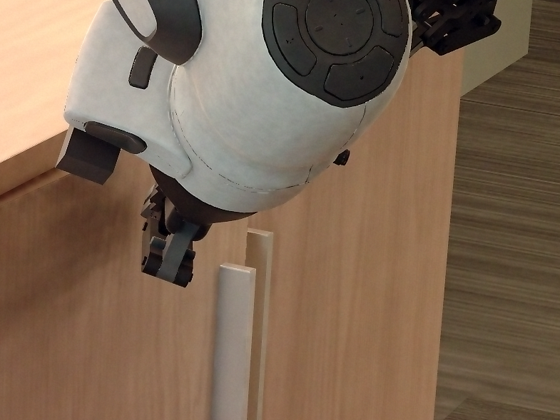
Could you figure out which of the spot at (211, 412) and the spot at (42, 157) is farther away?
the spot at (211, 412)

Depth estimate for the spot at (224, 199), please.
1.40m

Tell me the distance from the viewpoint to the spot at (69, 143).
1.41m

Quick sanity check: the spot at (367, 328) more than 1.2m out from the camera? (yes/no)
yes

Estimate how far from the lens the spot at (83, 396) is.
1.59m

